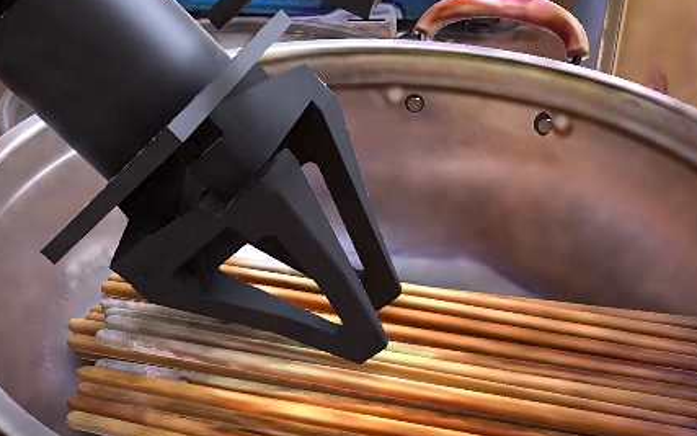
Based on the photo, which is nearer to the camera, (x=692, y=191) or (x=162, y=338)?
(x=162, y=338)

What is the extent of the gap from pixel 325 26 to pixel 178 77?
1.629ft

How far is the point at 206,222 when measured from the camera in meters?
0.28

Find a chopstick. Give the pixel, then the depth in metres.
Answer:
(123, 381), 0.341 metres

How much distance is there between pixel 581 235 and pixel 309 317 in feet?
0.56

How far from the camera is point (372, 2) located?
0.25 metres

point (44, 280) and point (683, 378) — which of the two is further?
point (44, 280)

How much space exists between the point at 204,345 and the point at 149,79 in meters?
0.11

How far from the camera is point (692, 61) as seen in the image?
0.43m

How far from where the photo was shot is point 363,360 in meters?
0.31

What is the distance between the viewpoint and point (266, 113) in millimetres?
295

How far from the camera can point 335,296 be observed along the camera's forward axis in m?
0.30

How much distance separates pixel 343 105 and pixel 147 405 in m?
0.17

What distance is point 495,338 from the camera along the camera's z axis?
0.35 metres

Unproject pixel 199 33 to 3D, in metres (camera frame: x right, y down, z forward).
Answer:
(-0.046, -0.058, 0.296)

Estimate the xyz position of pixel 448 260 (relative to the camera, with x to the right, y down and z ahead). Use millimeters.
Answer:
(48, 20, 448)

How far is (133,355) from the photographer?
1.148ft
